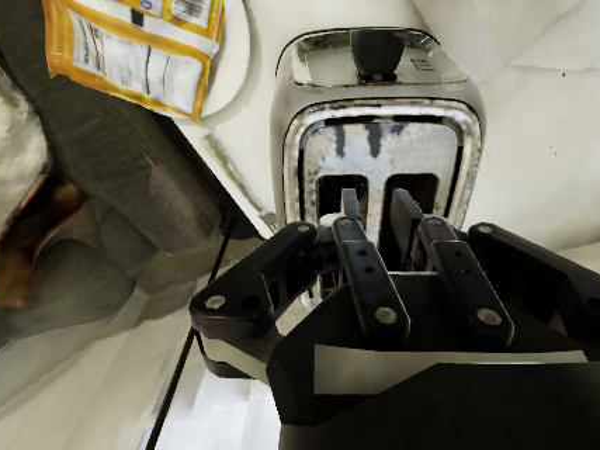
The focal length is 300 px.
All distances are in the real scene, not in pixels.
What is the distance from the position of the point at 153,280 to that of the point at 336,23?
1720 mm

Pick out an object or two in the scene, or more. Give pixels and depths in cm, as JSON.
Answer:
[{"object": "white plate", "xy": [232, 66], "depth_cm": 32.5}]

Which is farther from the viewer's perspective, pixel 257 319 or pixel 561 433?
pixel 257 319

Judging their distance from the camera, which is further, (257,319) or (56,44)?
(56,44)

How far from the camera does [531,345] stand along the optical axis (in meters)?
0.070

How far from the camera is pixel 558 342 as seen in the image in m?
0.070

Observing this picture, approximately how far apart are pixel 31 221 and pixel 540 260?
37.94 inches

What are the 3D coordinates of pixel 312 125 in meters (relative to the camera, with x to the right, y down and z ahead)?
(0.009, -0.062, 0.187)

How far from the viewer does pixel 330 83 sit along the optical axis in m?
0.198

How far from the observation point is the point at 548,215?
42.1 centimetres

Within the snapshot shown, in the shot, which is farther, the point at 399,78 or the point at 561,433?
the point at 399,78

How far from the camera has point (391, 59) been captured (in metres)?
0.199

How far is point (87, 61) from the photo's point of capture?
317 mm

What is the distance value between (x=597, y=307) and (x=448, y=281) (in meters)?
0.043

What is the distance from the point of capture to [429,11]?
264 millimetres

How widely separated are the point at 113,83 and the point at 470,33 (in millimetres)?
352

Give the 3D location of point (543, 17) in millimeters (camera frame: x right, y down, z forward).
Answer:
(229, -195, 266)

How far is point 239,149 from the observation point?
1.297 feet
